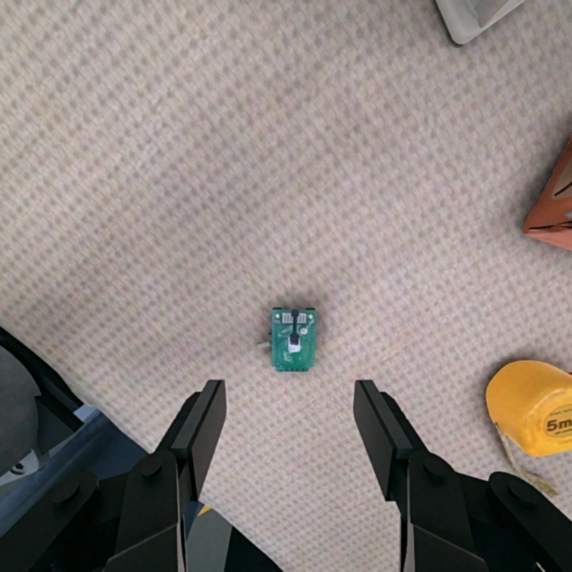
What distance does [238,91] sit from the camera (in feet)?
0.51

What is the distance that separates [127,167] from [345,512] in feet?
1.26

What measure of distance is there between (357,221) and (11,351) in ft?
1.05

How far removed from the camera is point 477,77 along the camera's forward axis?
0.15m

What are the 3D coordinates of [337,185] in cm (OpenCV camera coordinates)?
(3.8, -7.4, 16.6)

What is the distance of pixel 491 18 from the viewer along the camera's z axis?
13.1 cm

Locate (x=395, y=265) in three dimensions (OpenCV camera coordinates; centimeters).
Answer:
(8.7, -1.6, 18.0)

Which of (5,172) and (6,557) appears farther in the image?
(5,172)

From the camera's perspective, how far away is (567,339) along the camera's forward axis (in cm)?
19.5

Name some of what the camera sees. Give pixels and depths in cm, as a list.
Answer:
- yellow tape measure (541, 414): 16.9 cm
- small green toy (293, 340): 16.2 cm

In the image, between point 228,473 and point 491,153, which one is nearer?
point 491,153

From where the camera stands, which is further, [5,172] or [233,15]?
[5,172]

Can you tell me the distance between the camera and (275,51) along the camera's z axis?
14.8 cm

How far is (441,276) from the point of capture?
18.2 centimetres

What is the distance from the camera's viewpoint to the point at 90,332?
195 millimetres

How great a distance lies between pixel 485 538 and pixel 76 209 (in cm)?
26.8

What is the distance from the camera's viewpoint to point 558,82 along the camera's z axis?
0.15m

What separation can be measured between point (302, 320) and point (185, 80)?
0.604 ft
